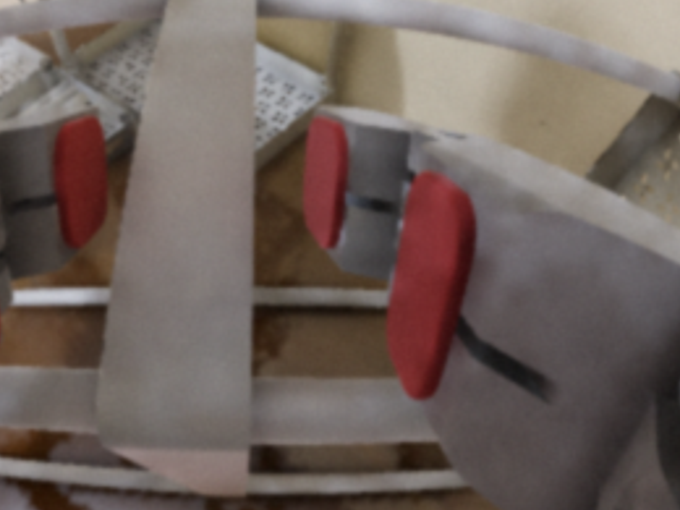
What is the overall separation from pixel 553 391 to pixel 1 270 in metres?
0.098

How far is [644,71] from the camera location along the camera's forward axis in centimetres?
22.5

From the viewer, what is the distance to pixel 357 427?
0.107 metres

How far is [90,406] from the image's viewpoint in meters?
0.097

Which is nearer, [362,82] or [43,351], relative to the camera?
[43,351]

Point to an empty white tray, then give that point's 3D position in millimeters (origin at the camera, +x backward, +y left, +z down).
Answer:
[27, 58], at (-603, 447, -322)

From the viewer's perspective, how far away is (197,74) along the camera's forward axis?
0.151 m

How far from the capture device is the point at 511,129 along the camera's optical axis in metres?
0.474

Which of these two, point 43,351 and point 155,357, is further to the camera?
point 43,351

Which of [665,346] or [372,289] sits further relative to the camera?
[372,289]

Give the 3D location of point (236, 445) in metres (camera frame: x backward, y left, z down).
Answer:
(-0.102, 0.023, 0.042)

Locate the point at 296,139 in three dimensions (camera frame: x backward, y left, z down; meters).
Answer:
(-0.577, 0.048, -0.138)

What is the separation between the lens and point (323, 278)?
0.489 meters

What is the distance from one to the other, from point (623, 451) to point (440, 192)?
0.037 m

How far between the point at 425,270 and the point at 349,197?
0.052 meters

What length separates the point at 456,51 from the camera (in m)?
0.455

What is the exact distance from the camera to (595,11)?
0.335m

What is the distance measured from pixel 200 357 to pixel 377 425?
0.143 ft
